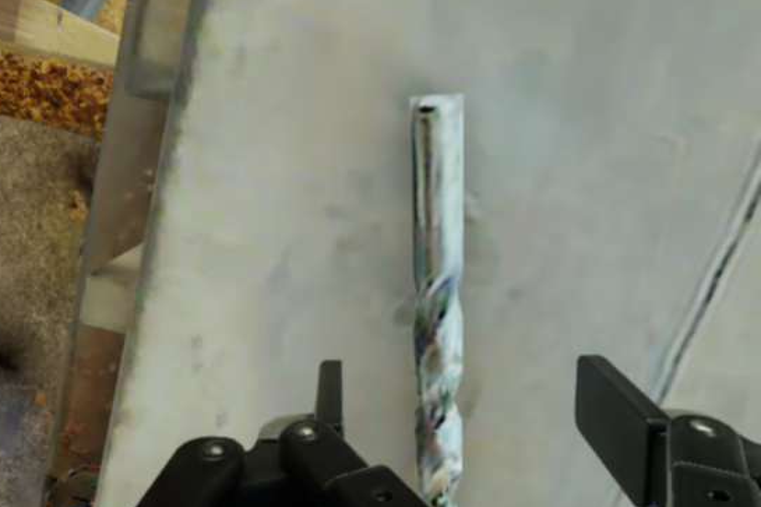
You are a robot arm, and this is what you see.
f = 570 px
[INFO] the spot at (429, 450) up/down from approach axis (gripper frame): 4.8 centimeters down
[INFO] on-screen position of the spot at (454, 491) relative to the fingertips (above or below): below
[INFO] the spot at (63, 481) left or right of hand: left
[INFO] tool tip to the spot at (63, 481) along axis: 14.0 centimeters
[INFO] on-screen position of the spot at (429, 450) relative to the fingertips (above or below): below
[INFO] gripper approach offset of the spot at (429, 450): 4.1 centimeters
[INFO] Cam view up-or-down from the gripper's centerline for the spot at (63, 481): down
